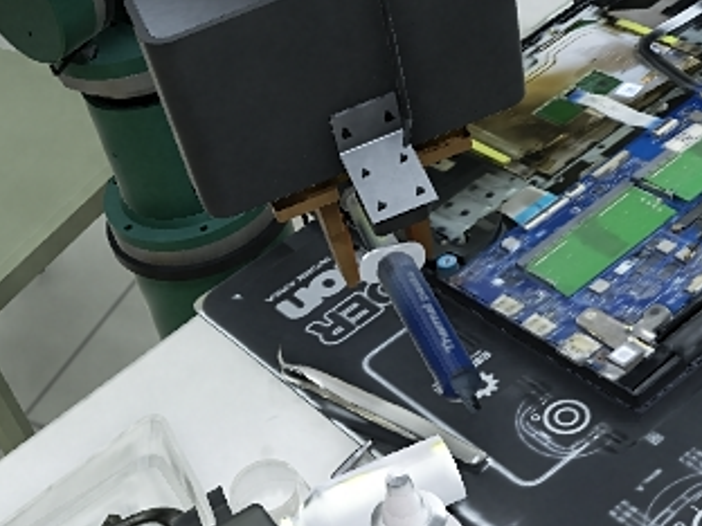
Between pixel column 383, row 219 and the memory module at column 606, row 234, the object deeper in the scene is the memory module at column 606, row 234.
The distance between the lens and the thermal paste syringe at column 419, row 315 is 581 millimeters.
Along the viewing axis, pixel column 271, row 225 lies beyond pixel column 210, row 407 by 352 millimeters.
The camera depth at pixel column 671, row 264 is 655 millimeters.
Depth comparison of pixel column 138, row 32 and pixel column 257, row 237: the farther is pixel column 257, row 237.
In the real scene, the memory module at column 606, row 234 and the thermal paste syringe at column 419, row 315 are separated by 134 millimeters, point to point.
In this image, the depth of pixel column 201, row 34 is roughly 509 millimeters.
